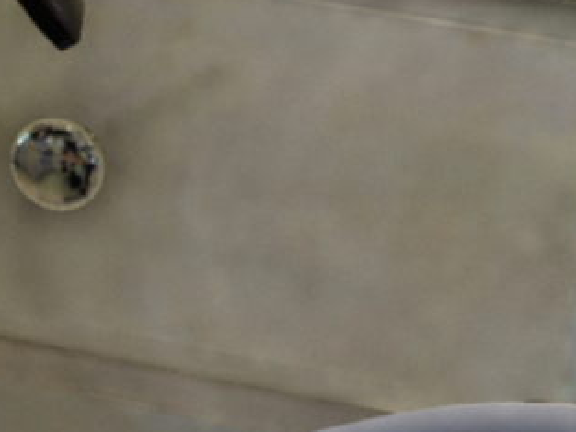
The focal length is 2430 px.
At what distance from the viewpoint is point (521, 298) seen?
2.590 ft

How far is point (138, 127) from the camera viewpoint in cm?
80.1

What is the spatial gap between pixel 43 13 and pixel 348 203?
0.422ft

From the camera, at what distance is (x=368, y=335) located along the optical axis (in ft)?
2.649

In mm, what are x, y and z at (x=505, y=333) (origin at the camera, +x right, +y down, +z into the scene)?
(71, 38, 795)

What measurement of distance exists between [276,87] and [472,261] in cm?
8.5

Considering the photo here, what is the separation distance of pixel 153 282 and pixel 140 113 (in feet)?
0.198

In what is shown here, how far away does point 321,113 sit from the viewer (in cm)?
78.3

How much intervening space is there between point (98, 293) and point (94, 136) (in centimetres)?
5.7

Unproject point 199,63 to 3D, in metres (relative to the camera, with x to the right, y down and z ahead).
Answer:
(-0.029, -0.050, 0.787)

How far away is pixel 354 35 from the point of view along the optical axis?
0.771 metres

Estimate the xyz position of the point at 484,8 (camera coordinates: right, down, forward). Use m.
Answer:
(0.062, -0.065, 0.760)

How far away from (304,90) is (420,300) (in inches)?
3.14

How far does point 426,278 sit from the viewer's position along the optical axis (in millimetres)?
795

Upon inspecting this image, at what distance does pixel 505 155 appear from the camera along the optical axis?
0.773 metres

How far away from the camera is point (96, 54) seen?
2.608 feet

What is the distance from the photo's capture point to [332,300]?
0.806 metres
